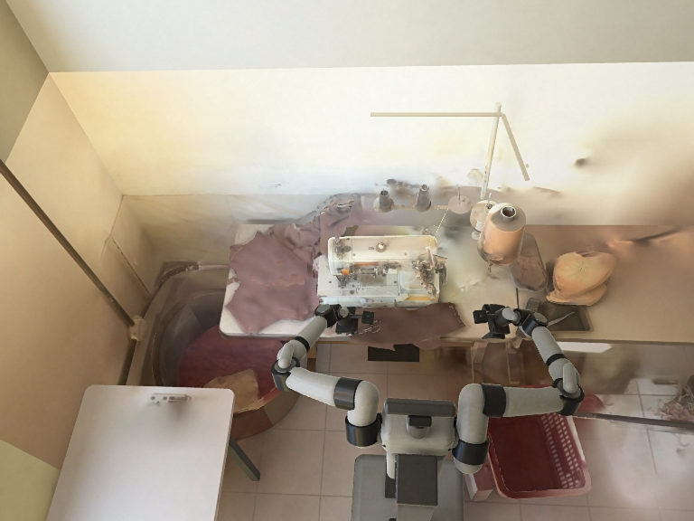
### between the surface at 531,326 and the surface at 649,290 which is further from camera
Answer in JSON.
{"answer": "surface at 649,290"}

### Check: the thread stand near 482,114 nearer than 0.9 metres to camera? Answer in JSON.
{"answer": false}

### What's the distance to the large peach thread cone near 501,223 from the camera position? Answer in m. Answer in JSON.
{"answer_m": 2.01}

### What depth would a depth sensor at the camera report for the surface at 346,42? Answer in m. Answer in JSON.
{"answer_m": 1.82}

### Which one is more in the foreground, the surface at 273,16 or the surface at 363,237? Answer in JSON.
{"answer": "surface at 273,16"}

### How far is the large peach thread cone near 501,223 to the thread stand near 482,114? Answer in m. Answer in JSON.
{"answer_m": 0.37}

### Can you see whether the surface at 664,316 or the surface at 253,55 is farther from the camera? Answer in JSON.
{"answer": "surface at 664,316"}

### Any idea how far the surface at 253,55 is from the surface at 363,237? Answer in m. Answer in JSON.
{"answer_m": 0.71}

